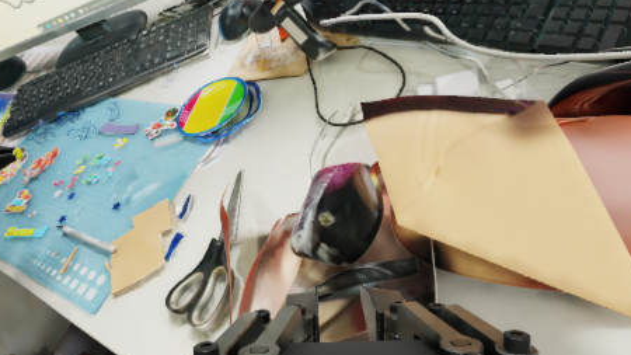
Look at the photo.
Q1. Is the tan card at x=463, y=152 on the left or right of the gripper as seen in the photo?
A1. Right.

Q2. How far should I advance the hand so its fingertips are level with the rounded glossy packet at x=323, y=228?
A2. About 15.1 centimetres.

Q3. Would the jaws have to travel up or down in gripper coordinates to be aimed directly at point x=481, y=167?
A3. Up.

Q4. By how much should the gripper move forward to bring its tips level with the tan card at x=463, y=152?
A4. About 10.7 centimetres.

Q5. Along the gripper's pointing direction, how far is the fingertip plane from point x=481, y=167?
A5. About 9.8 centimetres.

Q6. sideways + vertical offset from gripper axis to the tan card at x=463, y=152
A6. Right: 9.6 centimetres, up: 7.0 centimetres.

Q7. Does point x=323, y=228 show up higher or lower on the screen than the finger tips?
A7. Higher.

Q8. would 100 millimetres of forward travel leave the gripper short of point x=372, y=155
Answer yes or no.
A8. Yes.

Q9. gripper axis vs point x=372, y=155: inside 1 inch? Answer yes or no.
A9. No.

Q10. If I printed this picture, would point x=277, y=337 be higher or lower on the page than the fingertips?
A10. Lower.

